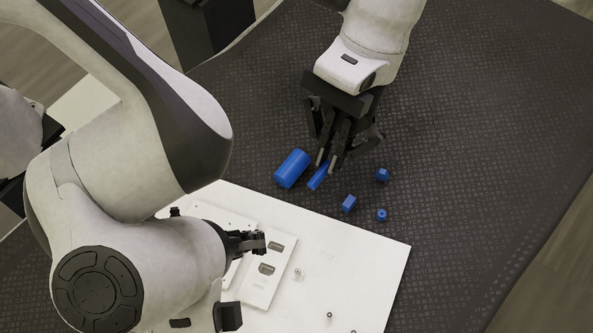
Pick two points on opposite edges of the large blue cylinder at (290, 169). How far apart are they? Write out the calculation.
Actual size ~ 6.5 cm
Edge pixels: (279, 184), (305, 152)
Apparent size = sqrt((305 - 279)**2 + (184 - 152)**2) = 41 px
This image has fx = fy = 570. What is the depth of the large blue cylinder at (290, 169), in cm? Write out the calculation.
Depth = focal length * actual size / apparent size = 570 * 6.5 / 41 = 90.4 cm
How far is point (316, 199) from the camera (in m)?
0.888
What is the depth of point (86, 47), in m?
0.399
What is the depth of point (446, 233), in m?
0.853
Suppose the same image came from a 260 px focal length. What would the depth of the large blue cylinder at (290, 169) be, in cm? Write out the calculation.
Depth = focal length * actual size / apparent size = 260 * 6.5 / 41 = 41.2 cm
